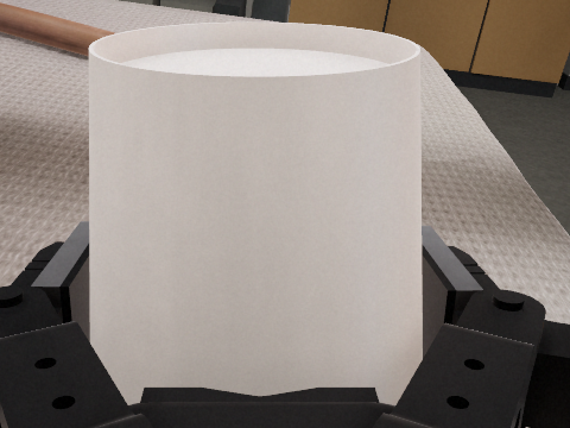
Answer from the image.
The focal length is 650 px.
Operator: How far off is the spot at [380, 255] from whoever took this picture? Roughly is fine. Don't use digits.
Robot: Ten centimetres
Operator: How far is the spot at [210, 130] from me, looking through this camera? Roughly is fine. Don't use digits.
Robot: Eight centimetres
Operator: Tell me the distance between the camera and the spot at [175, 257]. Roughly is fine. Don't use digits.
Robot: Nine centimetres
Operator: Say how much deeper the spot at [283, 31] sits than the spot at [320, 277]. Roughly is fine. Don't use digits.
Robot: Four centimetres
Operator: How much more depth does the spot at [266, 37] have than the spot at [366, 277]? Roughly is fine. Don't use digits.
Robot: Three centimetres
